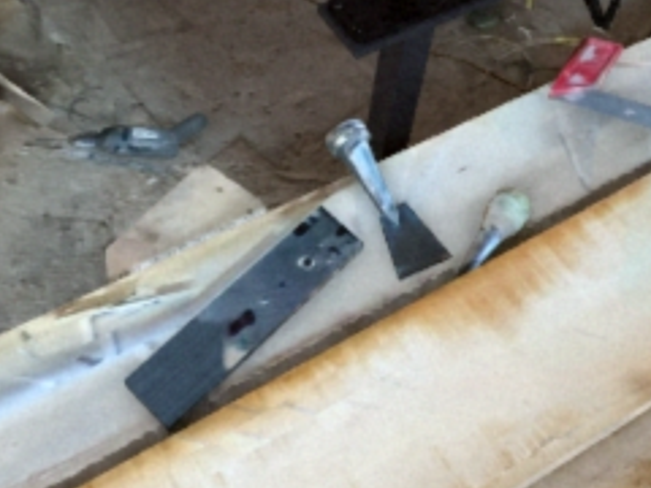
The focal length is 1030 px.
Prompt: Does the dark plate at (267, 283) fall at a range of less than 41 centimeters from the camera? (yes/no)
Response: No

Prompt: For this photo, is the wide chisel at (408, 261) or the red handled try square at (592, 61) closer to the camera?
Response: The wide chisel

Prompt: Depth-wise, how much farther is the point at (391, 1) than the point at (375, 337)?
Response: 23.4 centimeters

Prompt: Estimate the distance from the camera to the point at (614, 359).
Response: 92.9 centimeters

